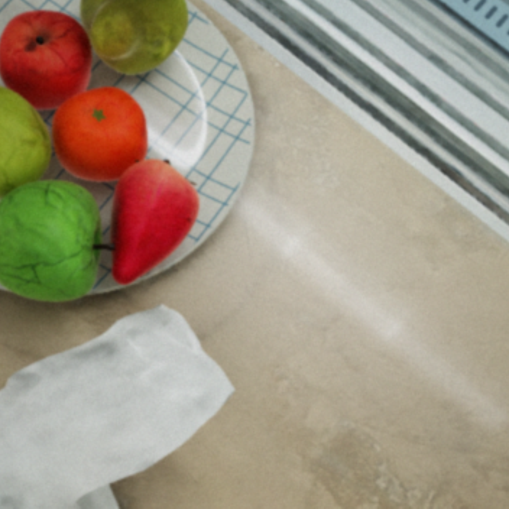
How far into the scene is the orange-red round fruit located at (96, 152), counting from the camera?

Somewhere near 428 millimetres.

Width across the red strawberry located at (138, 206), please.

I'd say 50 millimetres.

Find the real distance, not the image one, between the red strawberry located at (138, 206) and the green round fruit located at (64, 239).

About 48 millimetres, straight-line.

